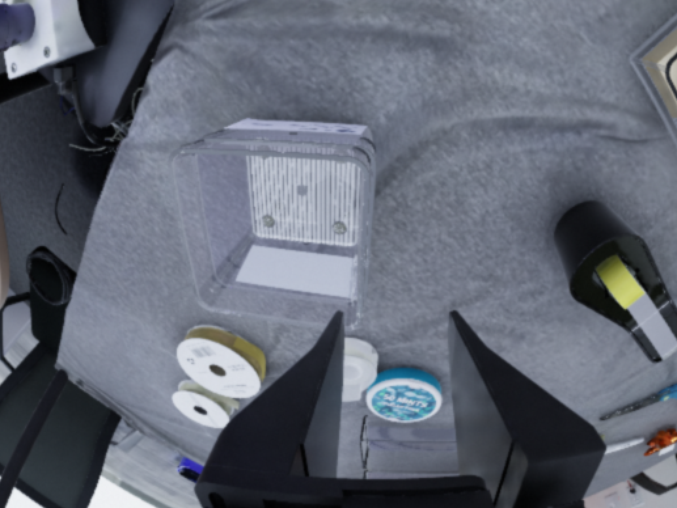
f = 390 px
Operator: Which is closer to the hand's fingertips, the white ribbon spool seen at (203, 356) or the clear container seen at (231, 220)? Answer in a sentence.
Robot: The clear container — that one's closer.
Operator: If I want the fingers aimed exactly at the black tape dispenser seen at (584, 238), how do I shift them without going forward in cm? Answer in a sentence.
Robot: That's 12.5 cm to the right and 1.0 cm up.
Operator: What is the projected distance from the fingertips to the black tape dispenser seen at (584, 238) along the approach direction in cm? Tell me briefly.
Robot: Estimated 8.5 cm.
